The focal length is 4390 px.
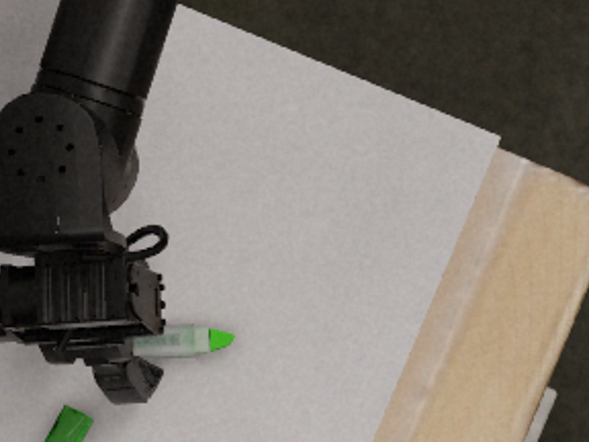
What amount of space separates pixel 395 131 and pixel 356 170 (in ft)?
0.134

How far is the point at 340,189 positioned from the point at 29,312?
0.382 meters

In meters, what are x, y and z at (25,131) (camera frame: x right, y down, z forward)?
(-0.174, -0.058, 2.842)

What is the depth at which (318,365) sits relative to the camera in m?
3.175

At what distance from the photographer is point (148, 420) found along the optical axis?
3.163 metres

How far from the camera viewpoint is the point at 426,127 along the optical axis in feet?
10.538

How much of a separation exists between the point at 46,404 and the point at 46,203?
1.176 ft

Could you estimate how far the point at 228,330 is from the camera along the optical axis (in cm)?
317.8

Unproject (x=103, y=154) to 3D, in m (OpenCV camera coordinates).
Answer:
(-0.124, -0.043, 2.847)

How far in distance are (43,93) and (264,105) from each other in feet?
1.297

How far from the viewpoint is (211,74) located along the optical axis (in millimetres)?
3215

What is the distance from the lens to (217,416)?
316.6 cm

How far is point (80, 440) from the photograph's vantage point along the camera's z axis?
3145mm

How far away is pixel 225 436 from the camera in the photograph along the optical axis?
3.163 m

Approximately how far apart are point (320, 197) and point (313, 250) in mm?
40

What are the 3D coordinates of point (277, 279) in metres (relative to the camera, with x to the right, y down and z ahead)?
(-0.013, 0.042, 3.187)

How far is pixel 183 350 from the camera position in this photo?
3.160m
